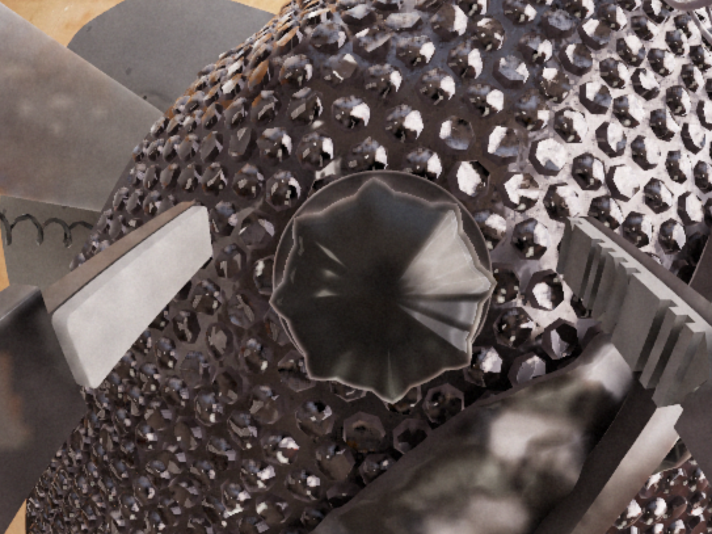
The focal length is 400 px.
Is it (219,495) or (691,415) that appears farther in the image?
(219,495)

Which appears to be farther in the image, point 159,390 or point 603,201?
point 159,390

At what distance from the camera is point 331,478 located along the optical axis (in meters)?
0.091

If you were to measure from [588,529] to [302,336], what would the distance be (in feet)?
0.255

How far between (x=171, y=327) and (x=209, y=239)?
4.7cm

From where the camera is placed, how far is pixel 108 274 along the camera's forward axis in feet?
0.160

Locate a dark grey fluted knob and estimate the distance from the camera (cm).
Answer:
(375, 326), 5.5 cm

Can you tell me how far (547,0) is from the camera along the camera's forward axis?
8.7cm

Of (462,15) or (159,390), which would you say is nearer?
(462,15)

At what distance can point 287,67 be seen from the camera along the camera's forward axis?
93mm

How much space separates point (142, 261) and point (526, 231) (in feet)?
0.257

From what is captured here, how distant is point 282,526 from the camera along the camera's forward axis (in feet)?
0.315

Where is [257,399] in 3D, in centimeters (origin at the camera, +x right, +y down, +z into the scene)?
(-2.5, 3.3, 9.5)

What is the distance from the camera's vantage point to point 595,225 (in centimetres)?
6.9

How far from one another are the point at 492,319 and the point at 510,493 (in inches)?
1.71

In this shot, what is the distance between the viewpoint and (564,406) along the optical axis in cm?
7.8

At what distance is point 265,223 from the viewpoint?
0.096 meters

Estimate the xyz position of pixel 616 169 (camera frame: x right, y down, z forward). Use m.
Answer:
(0.066, -0.024, 0.084)
